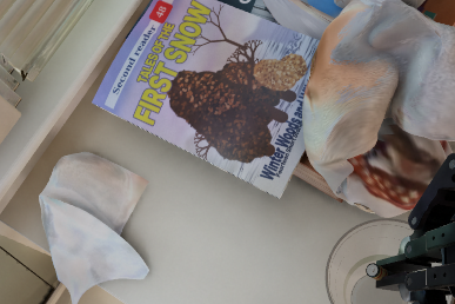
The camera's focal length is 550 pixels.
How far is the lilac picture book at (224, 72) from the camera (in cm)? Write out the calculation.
Actual span: about 15.0 cm
Opposite edges: (186, 150), (253, 15)
Apparent span = sqrt((253 - 186)^2 + (150 - 15)^2) = 151 px
Depth = focal length * actual span / apparent span = 550 * 15.0 / 151 = 54.6 cm
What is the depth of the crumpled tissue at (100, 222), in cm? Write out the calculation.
Actual span: about 14.2 cm
Opposite edges: (82, 152), (115, 278)
Apparent span = sqrt((115 - 82)^2 + (278 - 152)^2) = 130 px
Depth = focal length * actual span / apparent span = 550 * 14.2 / 130 = 60.1 cm
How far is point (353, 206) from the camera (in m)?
0.543
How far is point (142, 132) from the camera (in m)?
0.615
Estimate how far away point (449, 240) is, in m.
0.321
